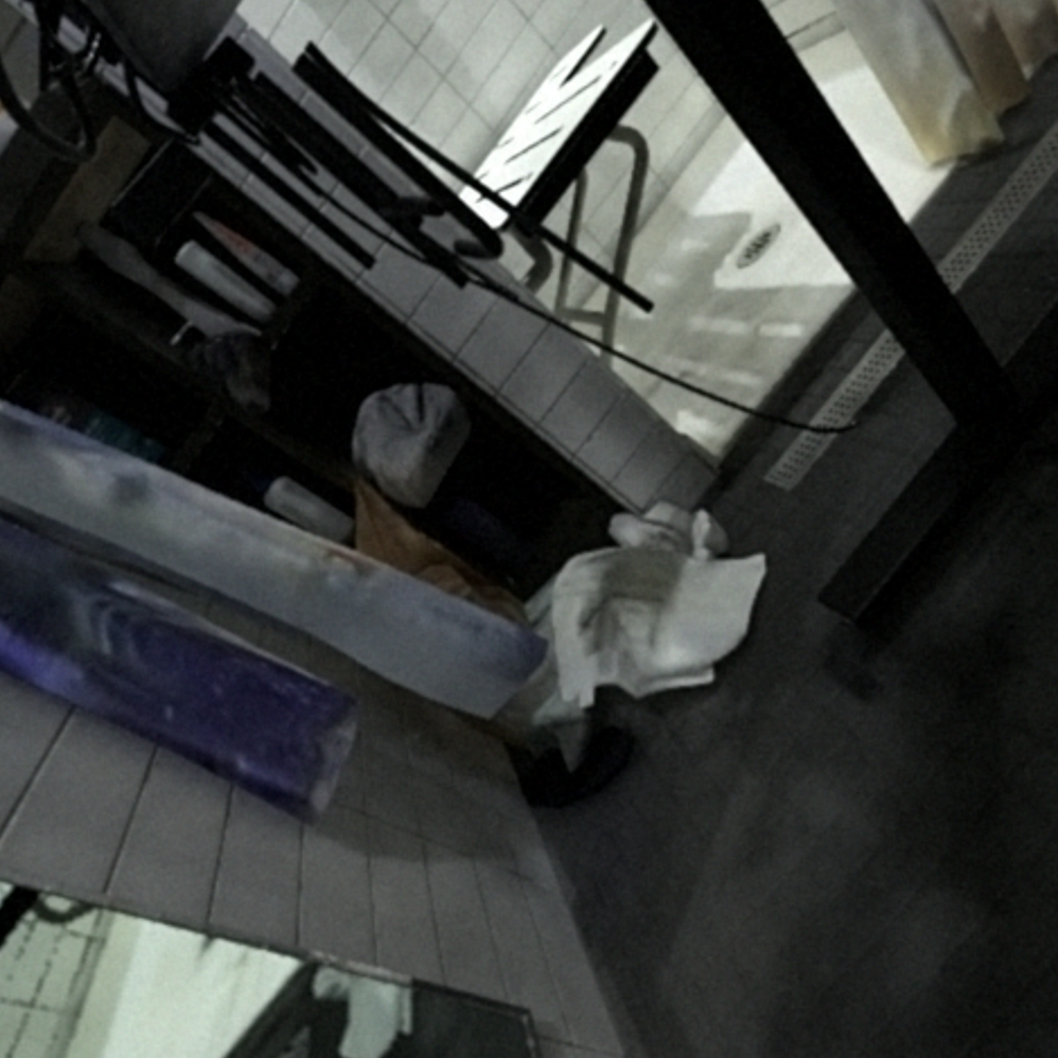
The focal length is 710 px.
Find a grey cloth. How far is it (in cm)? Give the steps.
Pixel: (402, 445)
Opposite edges: (378, 482), (436, 385)
Size in the image = √((436 − 378)² + (482 − 385)²) = 113 px
True size ≈ 15.9 cm
Distance = focal length × true size / size in the image = 710 × 15.9 / 113 = 99.9 cm
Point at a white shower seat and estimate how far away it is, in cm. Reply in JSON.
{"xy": [583, 129], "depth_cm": 94.3}
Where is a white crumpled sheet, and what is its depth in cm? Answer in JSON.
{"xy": [607, 610], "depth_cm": 98.5}
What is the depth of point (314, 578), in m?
0.717
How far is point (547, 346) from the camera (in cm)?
99.4
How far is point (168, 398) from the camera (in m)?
1.056
